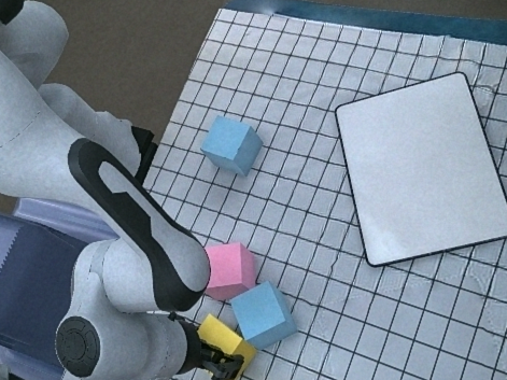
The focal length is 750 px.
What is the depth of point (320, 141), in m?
1.306
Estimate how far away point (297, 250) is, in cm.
123.1
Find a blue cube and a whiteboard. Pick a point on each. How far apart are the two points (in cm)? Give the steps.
Blue cube: pixel (252, 308), depth ~ 114.1 cm
Whiteboard: pixel (407, 136), depth ~ 124.4 cm
Gap across the image ~ 37.1 cm
Depth gap = 124.4 - 114.1 = 10.3 cm
Straight-line distance = sqrt(gap across the image**2 + depth gap**2) = sqrt(37.1**2 + 10.3**2) = 38.5 cm
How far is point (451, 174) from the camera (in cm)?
118.5
